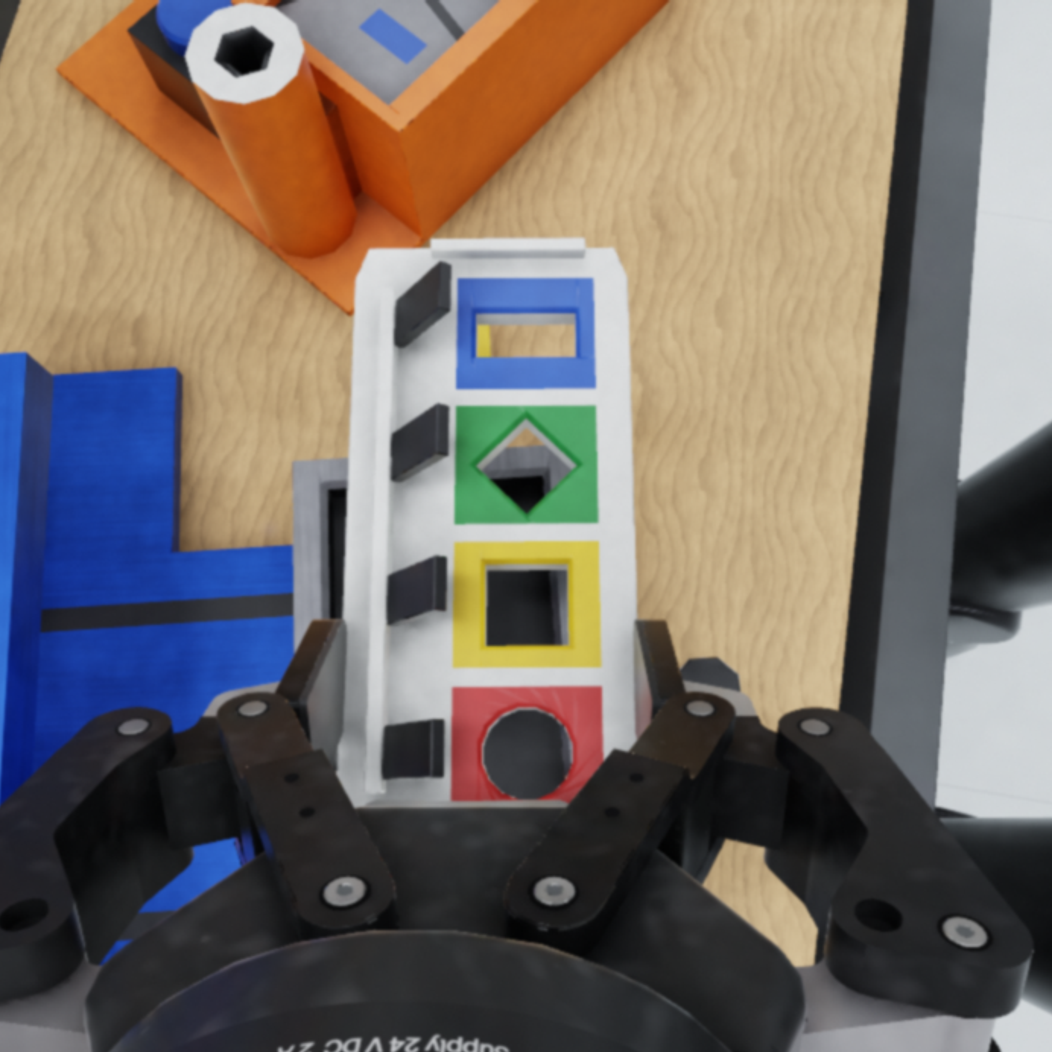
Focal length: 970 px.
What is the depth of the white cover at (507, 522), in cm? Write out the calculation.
Actual size ≈ 6.3 cm
Edge pixels: (346, 522), (633, 522)
Apparent size = 633 - 346 = 287 px
Depth = focal length · actual size / apparent size = 970 · 6.3 / 287 = 21.3 cm
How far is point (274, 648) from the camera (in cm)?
32.5
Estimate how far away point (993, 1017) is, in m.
0.115
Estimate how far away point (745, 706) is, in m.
0.179
